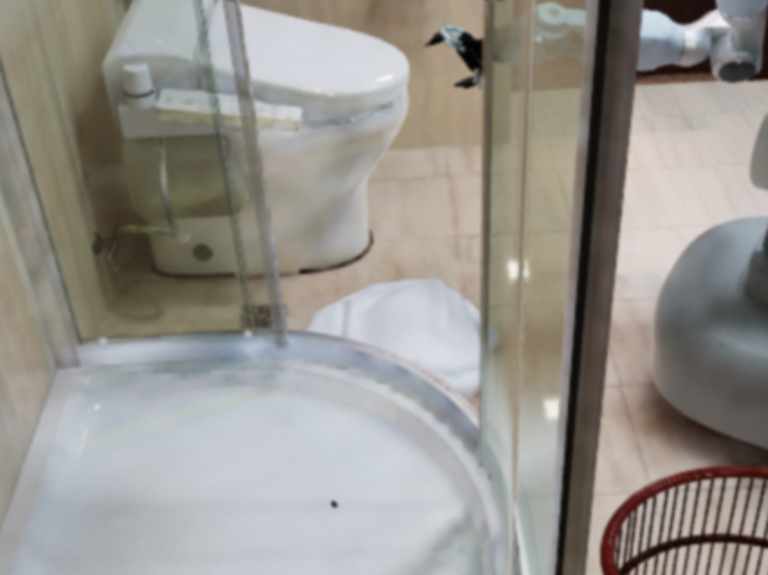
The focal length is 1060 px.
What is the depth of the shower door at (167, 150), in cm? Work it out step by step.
Physical span ≈ 43.5 cm
Edges: (14, 172), (259, 137)
Span in pixels = √((259 - 14)² + (172 - 137)²) = 247 px
Distance from the camera = focal length · physical span / span in pixels = 1060 · 43.5 / 247 = 186.7 cm
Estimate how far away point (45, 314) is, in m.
2.056
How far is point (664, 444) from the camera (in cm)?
208.9
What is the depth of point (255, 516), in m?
1.875
